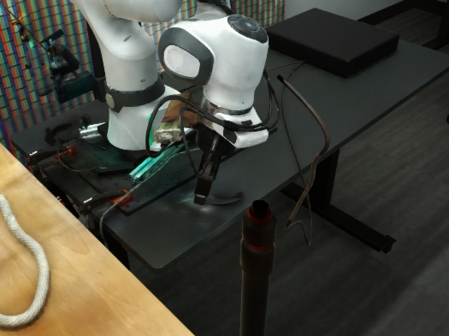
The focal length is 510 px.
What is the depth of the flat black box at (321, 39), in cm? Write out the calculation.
Actual size ≈ 35.4 cm
Edges: (272, 24), (380, 58)
Size in pixels = sqrt((380 - 272)^2 + (58 - 24)^2) = 113 px
Distance from the camera = focal length * actual size / size in pixels = 510 * 35.4 / 113 = 159.8 cm
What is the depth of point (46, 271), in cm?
90.4
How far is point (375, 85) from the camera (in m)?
1.422
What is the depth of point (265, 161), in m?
1.154
